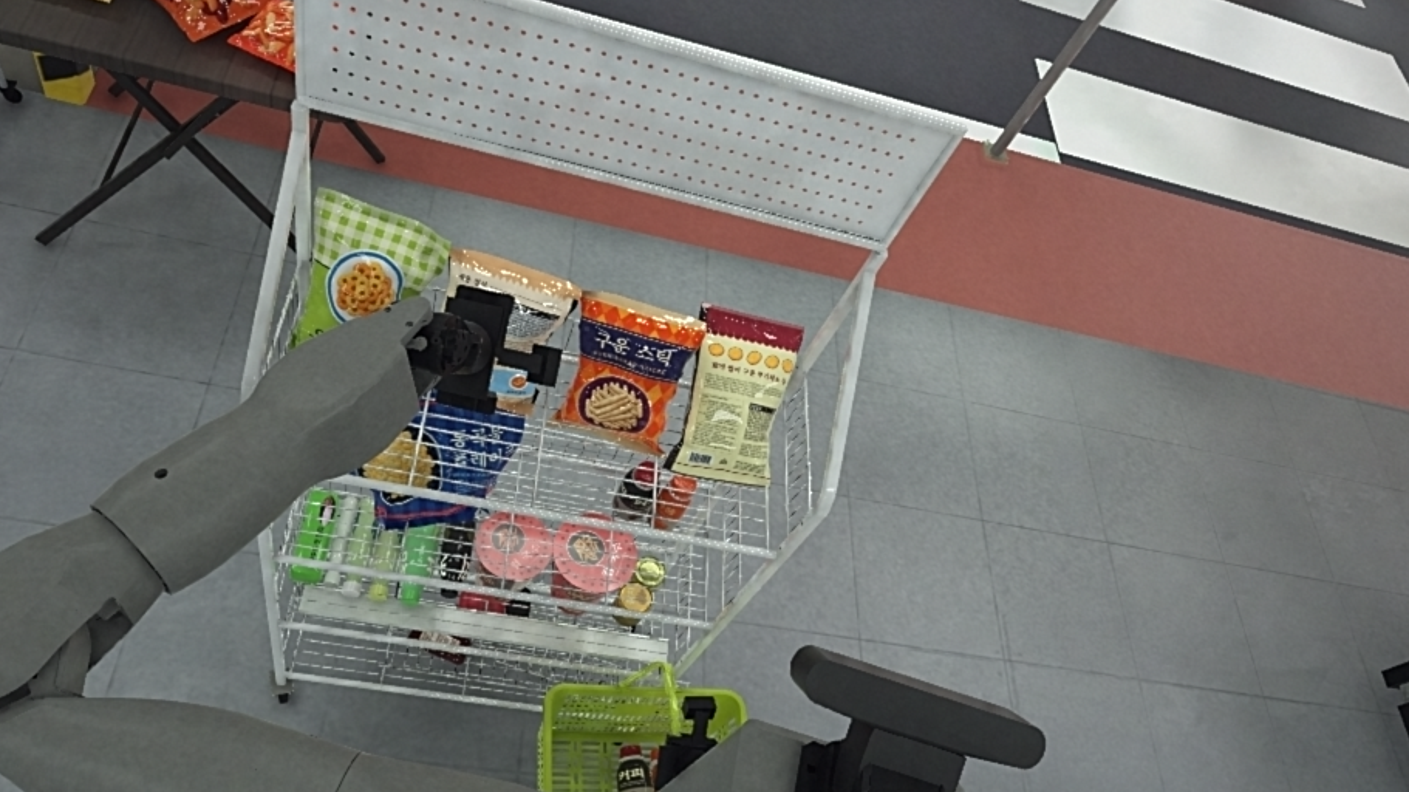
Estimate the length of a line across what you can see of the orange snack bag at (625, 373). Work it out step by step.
Real size ≈ 20.2 cm
Opposite edges: (607, 440), (646, 303)
Size in pixels = sqrt((646 - 607)^2 + (440 - 303)^2) = 142 px
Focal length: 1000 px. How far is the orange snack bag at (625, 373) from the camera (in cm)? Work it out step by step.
Depth = focal length * real size / size in pixels = 1000 * 20.2 / 142 = 142.3 cm
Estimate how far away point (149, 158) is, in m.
2.058
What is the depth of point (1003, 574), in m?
2.603
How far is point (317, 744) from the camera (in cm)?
73.4
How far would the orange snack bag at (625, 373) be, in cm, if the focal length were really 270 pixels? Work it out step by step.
Depth = focal length * real size / size in pixels = 270 * 20.2 / 142 = 38.4 cm
